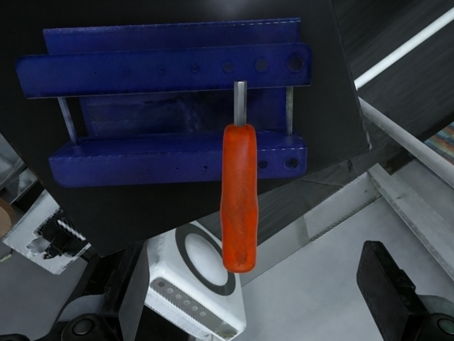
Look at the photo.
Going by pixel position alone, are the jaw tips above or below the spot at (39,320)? above
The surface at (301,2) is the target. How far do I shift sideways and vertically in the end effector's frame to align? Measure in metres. right by 0.049 m, then up by 0.093 m
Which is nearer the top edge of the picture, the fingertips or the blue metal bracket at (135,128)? the blue metal bracket at (135,128)
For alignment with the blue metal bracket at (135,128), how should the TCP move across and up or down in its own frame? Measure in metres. left by 0.097 m, then down by 0.012 m
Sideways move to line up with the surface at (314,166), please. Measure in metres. right by 0.076 m
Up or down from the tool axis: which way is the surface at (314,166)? down
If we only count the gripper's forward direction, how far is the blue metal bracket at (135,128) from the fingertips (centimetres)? 18.6 cm
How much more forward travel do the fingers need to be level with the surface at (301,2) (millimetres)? 190 mm
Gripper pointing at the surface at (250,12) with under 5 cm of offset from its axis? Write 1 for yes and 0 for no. 0
